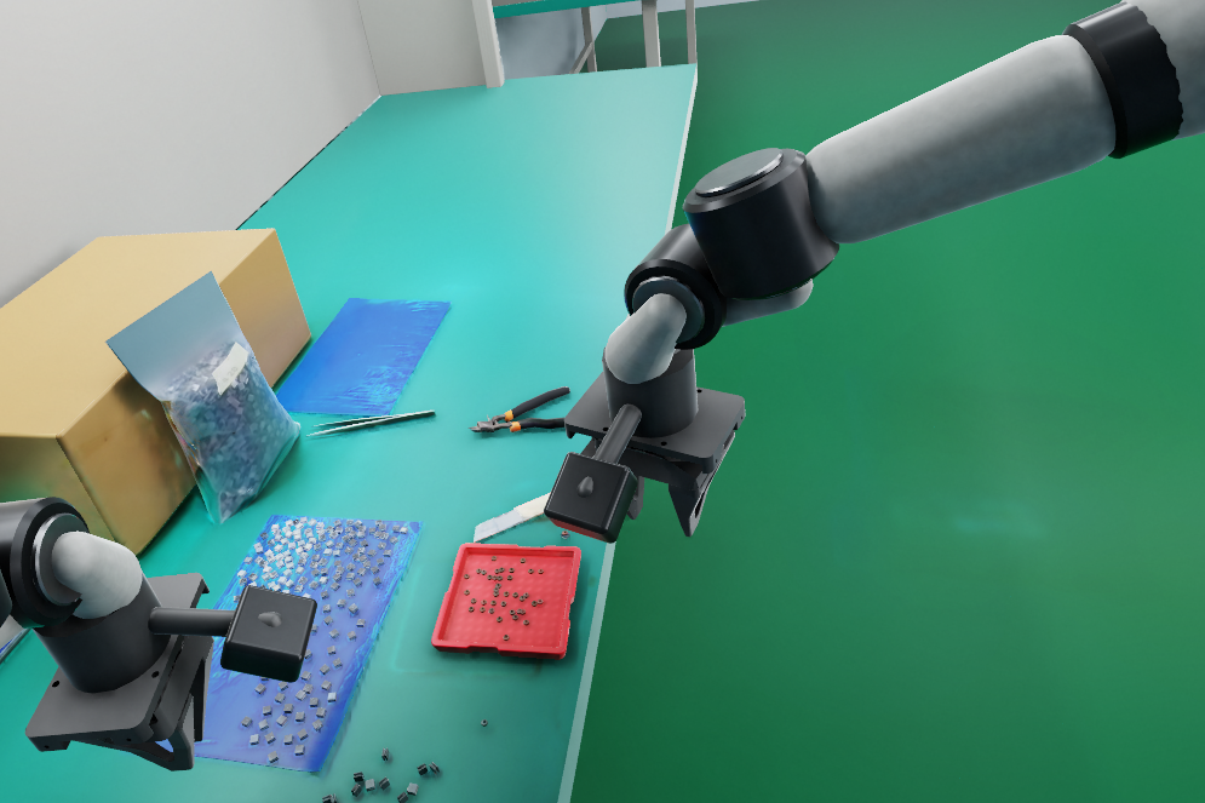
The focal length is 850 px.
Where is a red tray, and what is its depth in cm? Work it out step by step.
Location: (462, 632)
Endpoints: (444, 594), (571, 603)
Apparent span = √((571 − 444)² + (603 − 594)²) = 127 px
Actual span ≈ 9.9 cm
Distance from the camera = focal length × actual span ÷ apparent span = 850 × 9.9 ÷ 127 = 66.3 cm
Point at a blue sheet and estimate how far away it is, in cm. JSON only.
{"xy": [237, 697], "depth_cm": 61.9}
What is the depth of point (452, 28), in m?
1.80
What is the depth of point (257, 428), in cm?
78.2
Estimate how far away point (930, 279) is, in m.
2.28
